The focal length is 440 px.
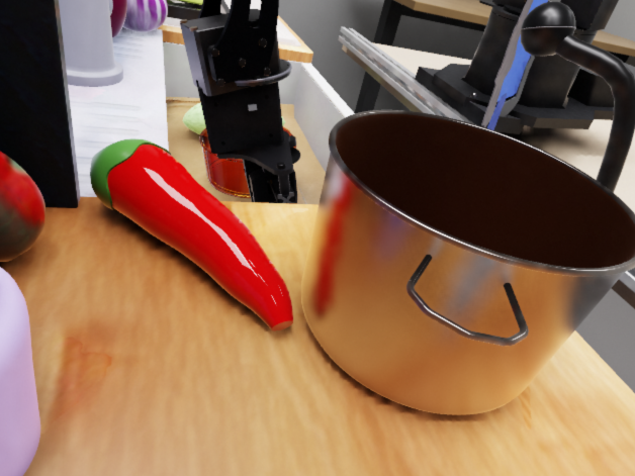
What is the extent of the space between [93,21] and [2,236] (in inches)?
8.23

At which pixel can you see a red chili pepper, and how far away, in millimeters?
(149, 176), 170 millimeters

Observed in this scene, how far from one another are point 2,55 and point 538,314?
18.6cm

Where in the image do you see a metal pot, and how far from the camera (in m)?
[480,227], 0.198 m

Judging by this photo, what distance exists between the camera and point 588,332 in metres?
1.443

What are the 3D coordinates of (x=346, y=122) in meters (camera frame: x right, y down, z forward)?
(0.010, -0.040, 0.154)

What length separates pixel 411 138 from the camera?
184mm

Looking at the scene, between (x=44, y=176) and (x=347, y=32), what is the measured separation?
0.576 metres

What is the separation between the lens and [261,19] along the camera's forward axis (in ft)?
0.766

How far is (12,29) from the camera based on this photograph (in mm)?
148

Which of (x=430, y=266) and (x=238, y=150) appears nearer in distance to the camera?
(x=430, y=266)

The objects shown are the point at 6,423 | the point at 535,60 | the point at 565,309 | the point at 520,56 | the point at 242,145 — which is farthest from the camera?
the point at 535,60

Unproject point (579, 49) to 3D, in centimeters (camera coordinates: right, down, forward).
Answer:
(15.2, -10.9, 26.3)

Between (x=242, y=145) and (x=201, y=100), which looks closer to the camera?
(x=201, y=100)

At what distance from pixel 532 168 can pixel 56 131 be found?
185 millimetres

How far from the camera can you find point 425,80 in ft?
1.568

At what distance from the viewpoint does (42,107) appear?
16.4cm

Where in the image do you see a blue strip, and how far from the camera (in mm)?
[512, 67], 370 mm

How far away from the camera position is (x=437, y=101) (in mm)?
450

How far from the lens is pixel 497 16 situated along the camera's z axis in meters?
0.410
